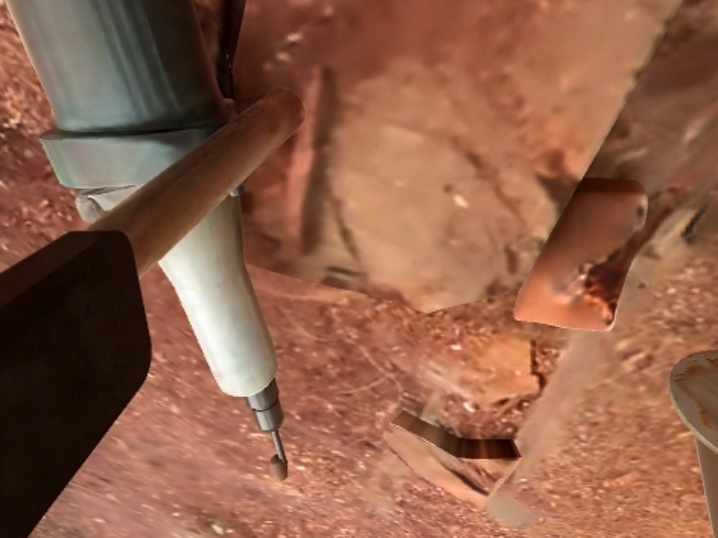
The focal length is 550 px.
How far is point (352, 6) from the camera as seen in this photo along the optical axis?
20.0 centimetres

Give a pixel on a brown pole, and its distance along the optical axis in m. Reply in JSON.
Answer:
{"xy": [162, 219], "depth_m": 0.160}

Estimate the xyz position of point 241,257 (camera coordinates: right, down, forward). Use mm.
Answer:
(-53, -6, 260)

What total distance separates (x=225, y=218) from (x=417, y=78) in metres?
0.10

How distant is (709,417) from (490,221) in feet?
0.38

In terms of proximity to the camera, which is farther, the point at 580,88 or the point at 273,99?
the point at 273,99

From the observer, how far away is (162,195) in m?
0.16

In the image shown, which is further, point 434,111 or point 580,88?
point 434,111

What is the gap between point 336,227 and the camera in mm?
265

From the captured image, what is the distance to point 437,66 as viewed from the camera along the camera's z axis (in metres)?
0.20

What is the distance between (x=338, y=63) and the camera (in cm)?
21.6

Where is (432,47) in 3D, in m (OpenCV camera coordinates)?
(0.028, -0.084, 0.198)

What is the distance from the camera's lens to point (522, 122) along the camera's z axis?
8.07 inches

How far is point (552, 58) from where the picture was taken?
7.32 inches

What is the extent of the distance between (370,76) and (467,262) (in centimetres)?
9.8

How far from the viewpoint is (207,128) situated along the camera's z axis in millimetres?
210

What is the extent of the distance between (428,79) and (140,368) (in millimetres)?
165

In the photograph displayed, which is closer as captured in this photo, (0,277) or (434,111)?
(0,277)
